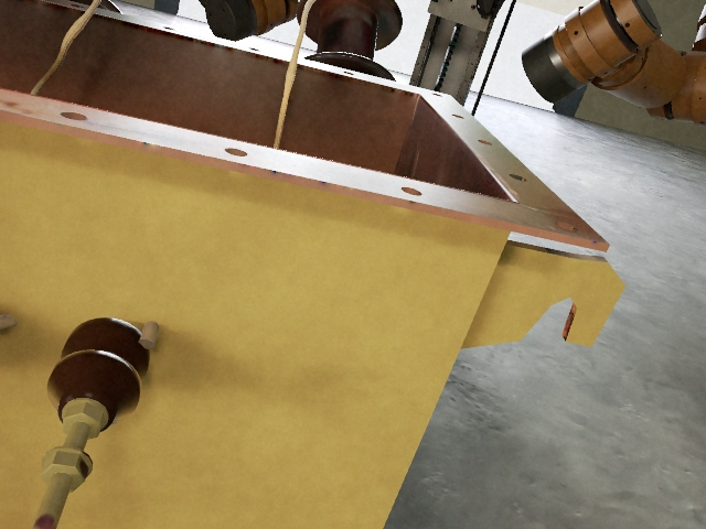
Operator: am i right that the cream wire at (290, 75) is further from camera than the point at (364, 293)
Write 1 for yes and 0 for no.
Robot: 1
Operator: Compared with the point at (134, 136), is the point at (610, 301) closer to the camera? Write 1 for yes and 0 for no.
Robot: 0
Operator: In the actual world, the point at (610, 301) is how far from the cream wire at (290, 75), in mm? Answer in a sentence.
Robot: It comes to 333 mm.
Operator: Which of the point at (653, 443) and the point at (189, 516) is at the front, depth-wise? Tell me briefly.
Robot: The point at (189, 516), I think.
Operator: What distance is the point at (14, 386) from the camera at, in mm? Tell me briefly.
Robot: Looks like 436 mm.
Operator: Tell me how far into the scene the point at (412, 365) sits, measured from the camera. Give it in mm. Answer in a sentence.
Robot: I'd estimate 458 mm.
